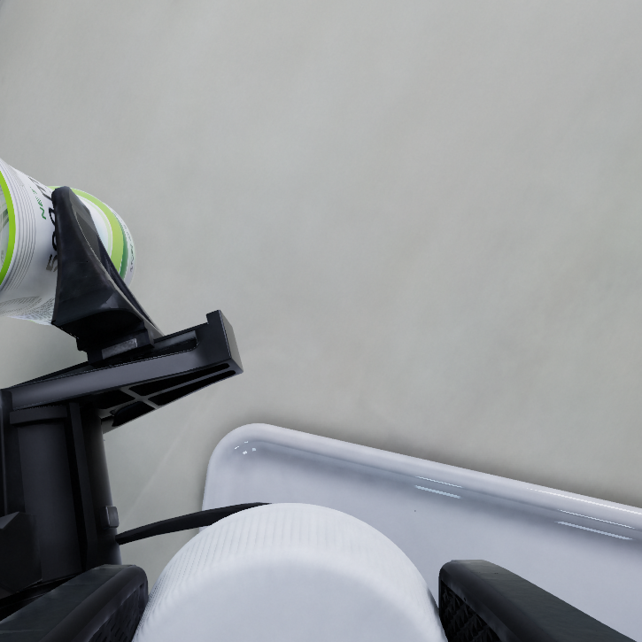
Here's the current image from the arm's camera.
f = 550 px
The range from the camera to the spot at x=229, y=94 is 12.4in.
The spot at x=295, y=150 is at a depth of 12.0in.
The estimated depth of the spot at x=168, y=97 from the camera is 12.9in.
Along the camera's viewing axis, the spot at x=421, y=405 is 11.3in out.
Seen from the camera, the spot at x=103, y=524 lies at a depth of 6.8in.
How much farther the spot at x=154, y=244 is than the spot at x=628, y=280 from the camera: 2.9in.
